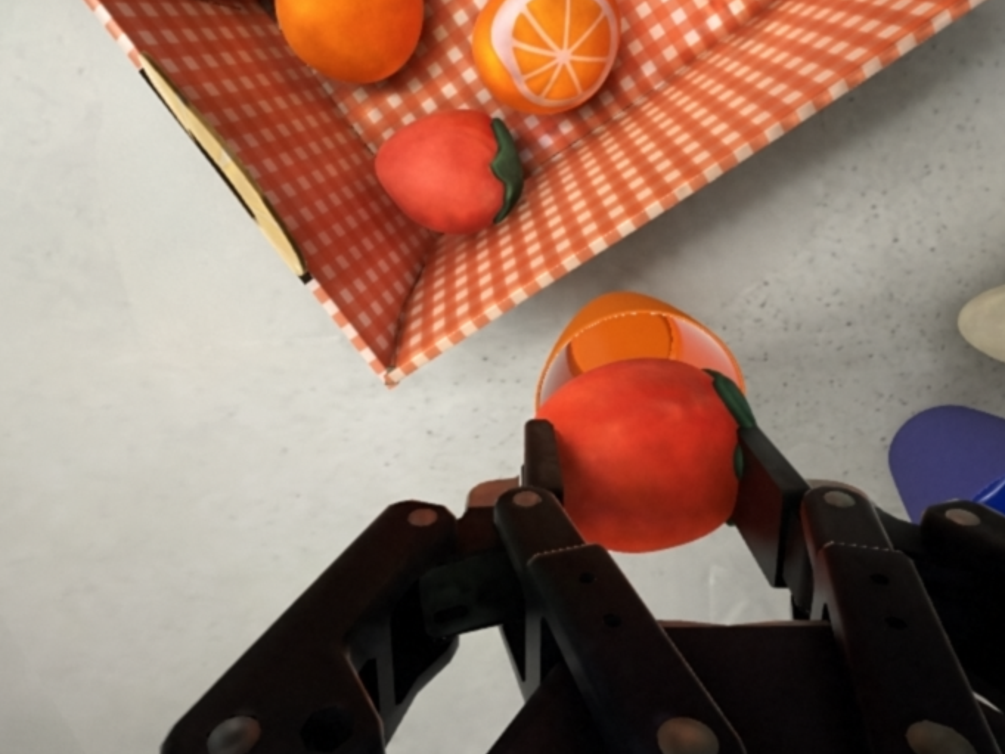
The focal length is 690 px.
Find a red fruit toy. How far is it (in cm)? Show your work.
Location: (630, 490)
Edges: (626, 360), (685, 544)
Size in the image = √((685 − 626)² + (544 − 360)²) = 193 px
Physical size ≈ 4.5 cm
Distance from the camera = focal length × physical size / size in the image = 690 × 4.5 / 193 = 16.1 cm
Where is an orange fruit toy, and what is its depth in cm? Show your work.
Location: (557, 68)
Edges: (483, 7), (609, 70)
Size in the image = √((609 − 483)² + (70 − 7)²) = 141 px
Physical size ≈ 5.4 cm
Distance from the camera = focal length × physical size / size in the image = 690 × 5.4 / 141 = 26.4 cm
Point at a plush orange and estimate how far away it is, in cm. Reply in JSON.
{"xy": [326, 18], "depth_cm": 24.9}
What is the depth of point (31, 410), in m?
0.373
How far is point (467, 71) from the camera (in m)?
0.295
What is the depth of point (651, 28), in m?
0.286
